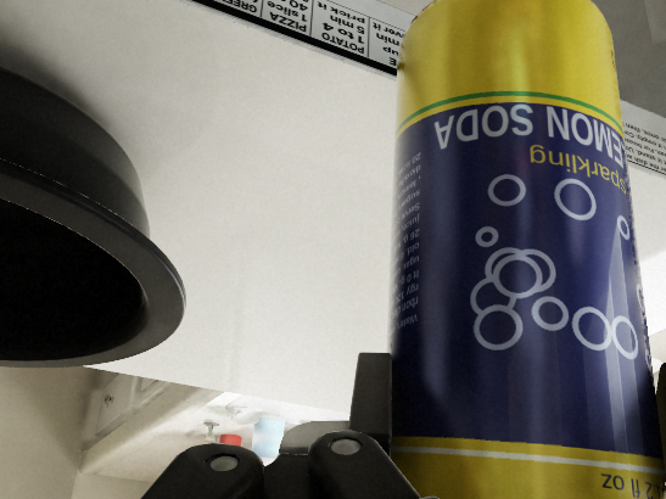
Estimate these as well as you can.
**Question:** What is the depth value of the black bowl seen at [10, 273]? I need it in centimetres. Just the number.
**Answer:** 35.1

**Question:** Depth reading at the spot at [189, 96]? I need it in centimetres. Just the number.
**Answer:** 26.2

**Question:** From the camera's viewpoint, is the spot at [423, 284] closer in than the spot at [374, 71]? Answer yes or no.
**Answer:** yes

